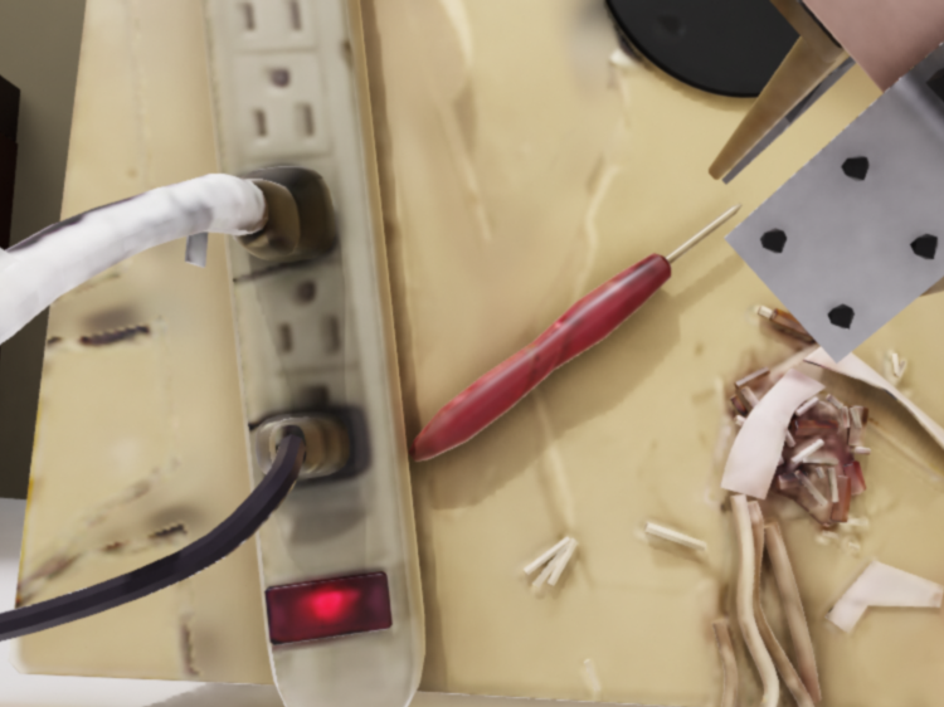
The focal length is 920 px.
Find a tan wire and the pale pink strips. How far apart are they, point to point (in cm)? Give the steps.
Tan wire: pixel (747, 520), depth ≈ 32.0 cm
Pale pink strips: pixel (767, 438), depth ≈ 32.1 cm
Difference in the image plane ≈ 2.9 cm
Depth difference = 32.1 - 32.0 = 0.1 cm
Total distance = √(difference in the image plane² + depth difference²) = √(2.9² + 0.1²) = 2.9 cm
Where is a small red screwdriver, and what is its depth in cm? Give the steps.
Location: (495, 395)
Opposite edges: (413, 459), (738, 203)
Size in the image = √((738 - 413)² + (459 - 203)²) = 414 px
Actual size ≈ 14.2 cm
Depth = focal length · actual size / size in the image = 920 · 14.2 / 414 = 31.6 cm
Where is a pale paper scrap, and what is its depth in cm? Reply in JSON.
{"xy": [908, 588], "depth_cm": 33.7}
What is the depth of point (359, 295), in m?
0.271
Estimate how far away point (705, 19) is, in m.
0.326
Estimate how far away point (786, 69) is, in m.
0.185
